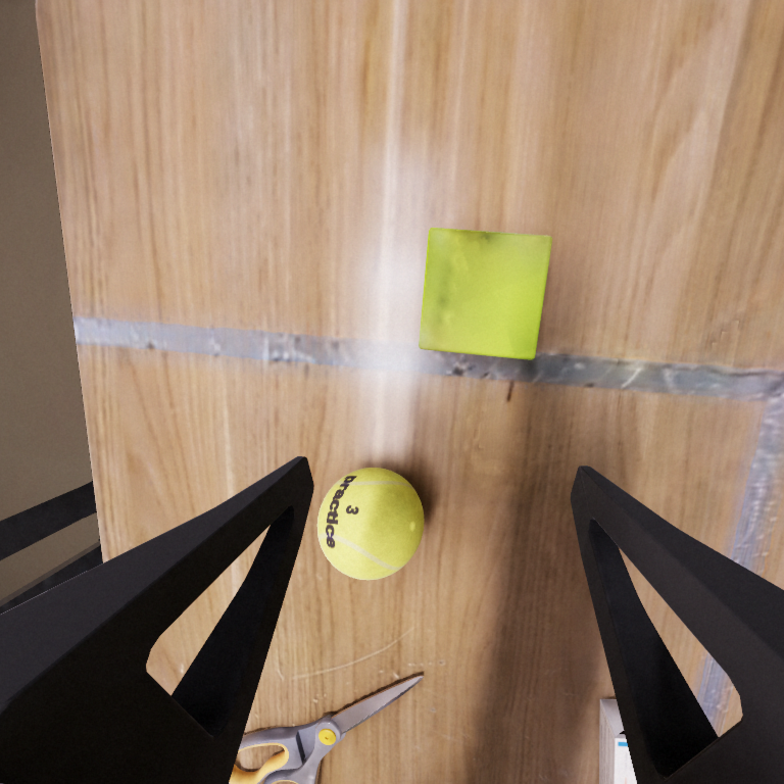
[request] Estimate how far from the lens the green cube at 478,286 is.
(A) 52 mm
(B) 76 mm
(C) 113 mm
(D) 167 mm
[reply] D
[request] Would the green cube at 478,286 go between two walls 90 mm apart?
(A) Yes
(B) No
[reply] A
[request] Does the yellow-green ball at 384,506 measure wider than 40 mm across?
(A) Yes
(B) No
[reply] A
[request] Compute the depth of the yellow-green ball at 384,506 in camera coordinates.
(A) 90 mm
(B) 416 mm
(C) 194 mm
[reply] C
